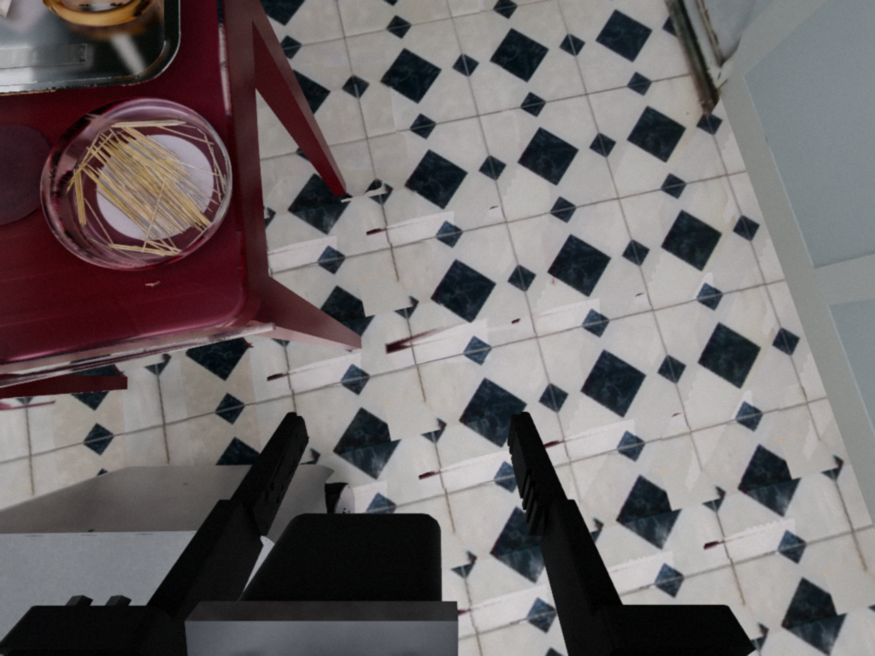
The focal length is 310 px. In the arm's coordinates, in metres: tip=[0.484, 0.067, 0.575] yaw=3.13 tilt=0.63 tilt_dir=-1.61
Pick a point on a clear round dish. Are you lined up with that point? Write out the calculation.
Clear round dish: at (64, 151)
Where the gripper would land if lowered vertically: (427, 373)
Error right in the picture ≈ -0.306 m
Error up in the picture ≈ 0.207 m
Picture right, in the arm's axes = (cos(yaw), sin(yaw)) = (cos(3.13), sin(3.13)) = (-1.000, 0.012)
Picture up, in the arm's axes = (-sin(yaw), cos(yaw)) = (-0.012, -1.000)
Move = error right × picture right + error up × picture up = -0.306 × (-1.000, 0.012) + 0.207 × (-0.012, -1.000) = (0.304, -0.211) m
Target = tip + move = (0.484, 0.067) + (0.304, -0.211) = (0.788, -0.144) m
Length of the move = √(0.304² + (-0.211)²) = 0.370 m
Lined up (within 0.02 m)? 0.370 ≥ 0.02, so no
